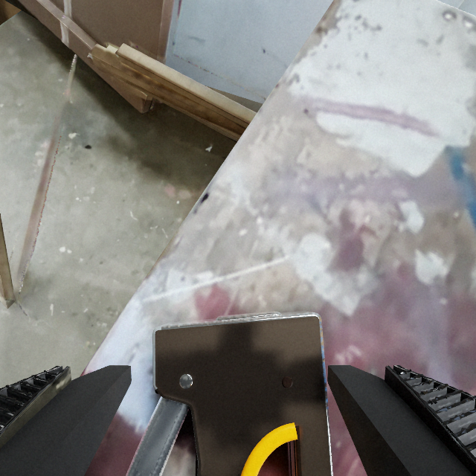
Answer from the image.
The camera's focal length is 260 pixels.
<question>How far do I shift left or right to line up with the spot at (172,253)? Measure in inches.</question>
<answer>1.3 in to the left</answer>
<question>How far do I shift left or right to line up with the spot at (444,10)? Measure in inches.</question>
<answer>6.2 in to the right</answer>
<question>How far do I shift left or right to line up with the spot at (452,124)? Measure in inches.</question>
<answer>5.7 in to the right</answer>
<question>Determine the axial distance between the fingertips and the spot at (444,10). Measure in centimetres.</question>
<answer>Roughly 8.8 cm</answer>
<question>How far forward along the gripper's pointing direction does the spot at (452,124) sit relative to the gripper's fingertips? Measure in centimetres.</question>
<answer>Roughly 5.4 cm</answer>
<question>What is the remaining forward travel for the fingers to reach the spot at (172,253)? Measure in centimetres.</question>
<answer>Roughly 2.5 cm</answer>
